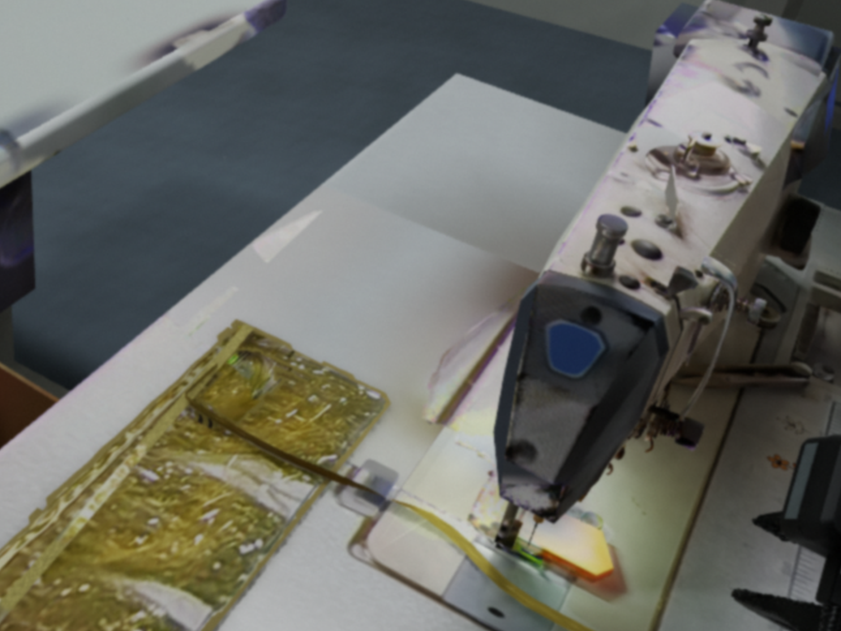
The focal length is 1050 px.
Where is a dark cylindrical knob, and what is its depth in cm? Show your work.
Pixel: (793, 219)
Edges: (777, 256), (806, 198)
Size in the image = √((806 − 777)² + (256 − 198)²) = 65 px
Real size ≈ 5.1 cm
Depth = focal length × real size / size in the image = 1050 × 5.1 / 65 = 82.4 cm
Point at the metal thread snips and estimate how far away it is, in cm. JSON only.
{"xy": [720, 377], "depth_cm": 82.6}
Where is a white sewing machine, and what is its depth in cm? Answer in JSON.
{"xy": [600, 426], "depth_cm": 55.2}
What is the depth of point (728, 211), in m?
0.616
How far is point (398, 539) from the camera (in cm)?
66.7
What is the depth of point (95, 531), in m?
0.642
